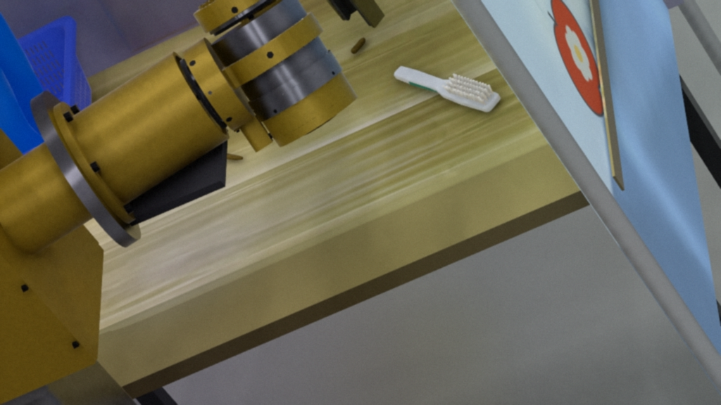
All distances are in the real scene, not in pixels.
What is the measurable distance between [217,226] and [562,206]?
492 mm

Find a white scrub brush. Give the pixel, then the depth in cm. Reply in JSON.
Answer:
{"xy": [473, 97], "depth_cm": 315.6}

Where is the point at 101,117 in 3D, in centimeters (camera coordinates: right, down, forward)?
(-25.3, -8.4, 263.2)

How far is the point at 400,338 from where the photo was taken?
4141mm

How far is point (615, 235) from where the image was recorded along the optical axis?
2.852m

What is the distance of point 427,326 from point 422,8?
87.5cm

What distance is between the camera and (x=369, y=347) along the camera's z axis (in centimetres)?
416.5

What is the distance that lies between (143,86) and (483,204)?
56.1 centimetres

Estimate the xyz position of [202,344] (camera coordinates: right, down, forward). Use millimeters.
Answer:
(-185, 167, 3141)

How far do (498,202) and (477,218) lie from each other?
30mm

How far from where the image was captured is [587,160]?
9.157ft

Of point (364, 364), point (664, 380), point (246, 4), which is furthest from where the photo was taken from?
point (364, 364)

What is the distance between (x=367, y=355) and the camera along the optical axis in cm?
415.4

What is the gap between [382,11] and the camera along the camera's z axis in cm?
340.9

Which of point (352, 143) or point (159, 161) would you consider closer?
point (159, 161)

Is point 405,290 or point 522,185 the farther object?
point 405,290

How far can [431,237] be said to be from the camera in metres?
3.059

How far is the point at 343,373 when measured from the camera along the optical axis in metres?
4.154
